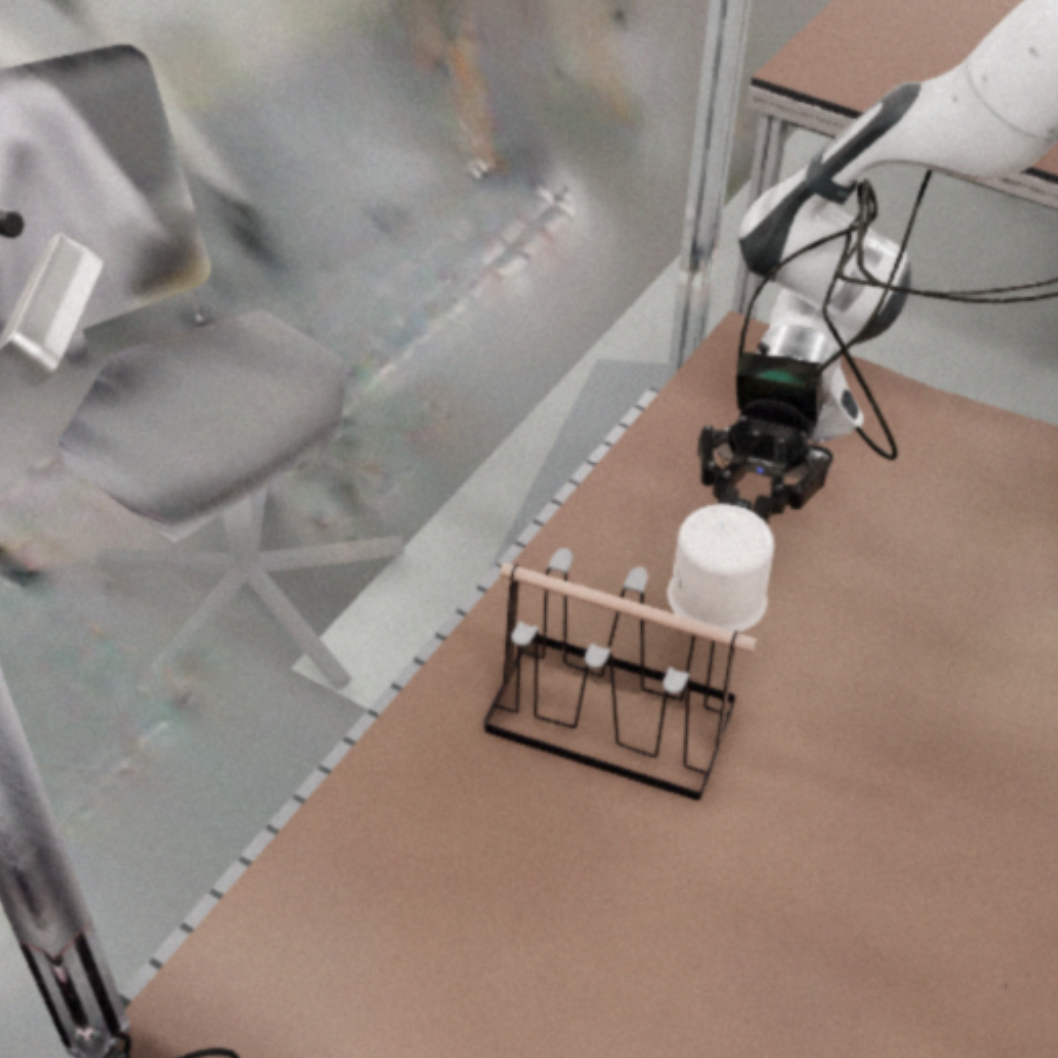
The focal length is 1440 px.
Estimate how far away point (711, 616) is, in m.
1.343
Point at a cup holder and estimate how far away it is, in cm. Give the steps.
Position in the image: (690, 627)
Opposite edges: (578, 763), (641, 566)
Size in the image = √((641 - 578)² + (763 - 566)²) = 207 px
Physical size ≈ 20.6 cm
Distance from the camera = focal length × physical size / size in the image = 1440 × 20.6 / 207 = 143.3 cm
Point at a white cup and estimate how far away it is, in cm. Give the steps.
Position in the image: (711, 557)
Opposite edges: (675, 552), (769, 571)
Size in the image = √((769 - 675)² + (571 - 552)²) = 96 px
Physical size ≈ 8.7 cm
Distance from the camera = focal length × physical size / size in the image = 1440 × 8.7 / 96 = 130.5 cm
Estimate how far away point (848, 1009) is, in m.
1.256
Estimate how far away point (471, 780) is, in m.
1.410
